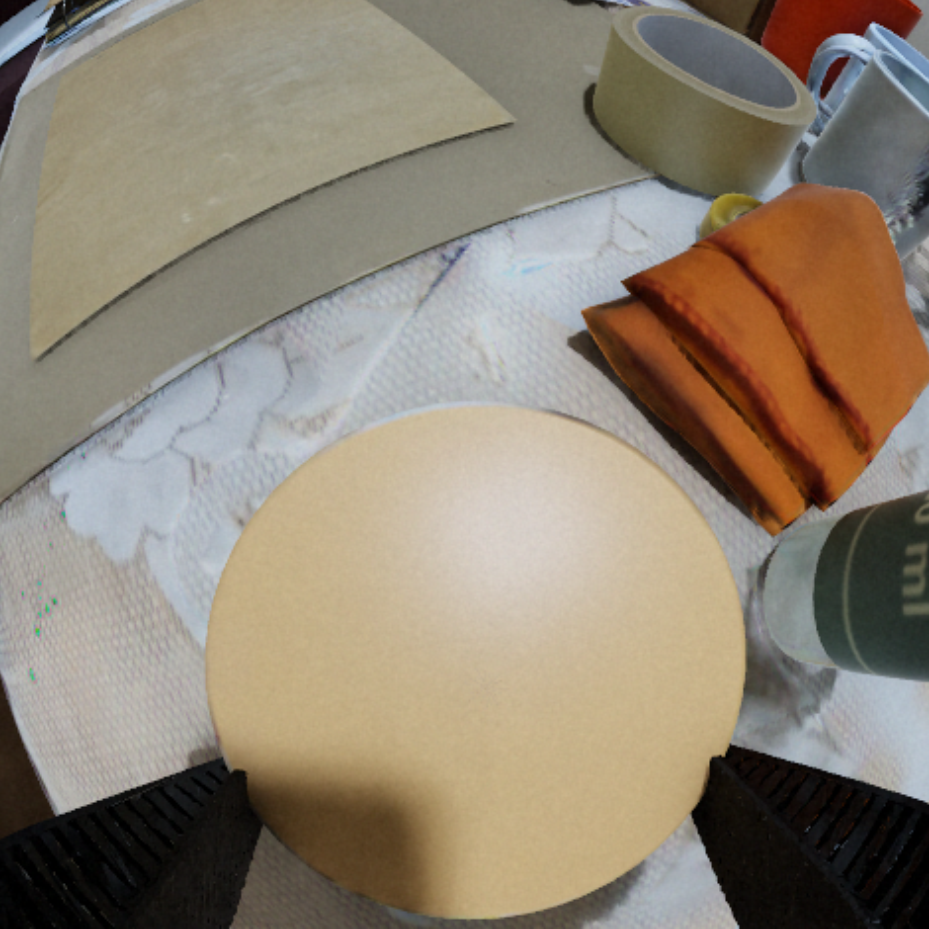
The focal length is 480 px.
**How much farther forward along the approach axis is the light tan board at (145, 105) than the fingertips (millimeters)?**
150 millimeters

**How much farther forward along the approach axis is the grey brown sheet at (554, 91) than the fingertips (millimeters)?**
138 millimeters

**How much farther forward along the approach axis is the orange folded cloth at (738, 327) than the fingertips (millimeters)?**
50 millimeters

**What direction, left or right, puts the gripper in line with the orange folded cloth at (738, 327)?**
right

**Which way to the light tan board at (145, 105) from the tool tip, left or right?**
left

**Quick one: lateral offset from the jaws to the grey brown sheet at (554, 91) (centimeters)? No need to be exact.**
5 centimeters right

